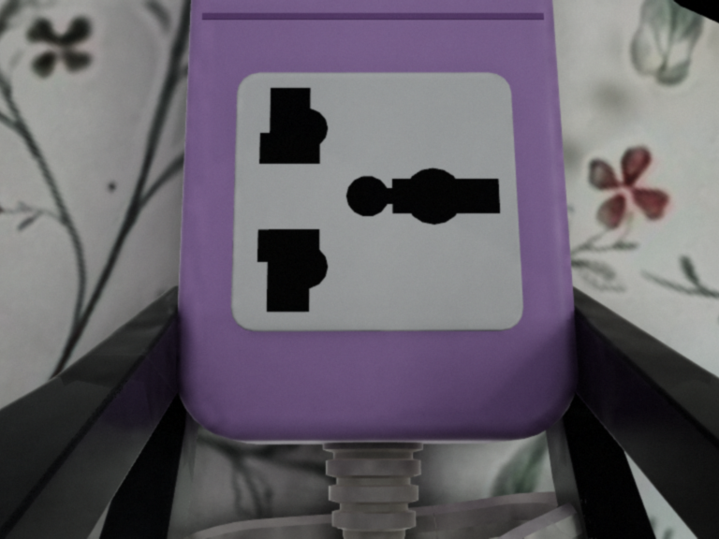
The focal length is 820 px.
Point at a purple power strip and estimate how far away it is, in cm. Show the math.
Pixel: (339, 249)
Edge pixels: (179, 269), (572, 269)
Apparent size = 572 - 179 = 393 px
Actual size ≈ 4.7 cm
Distance = focal length · actual size / apparent size = 820 · 4.7 / 393 = 9.8 cm
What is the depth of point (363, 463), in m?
0.101
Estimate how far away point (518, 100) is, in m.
0.103
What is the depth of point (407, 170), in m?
0.100
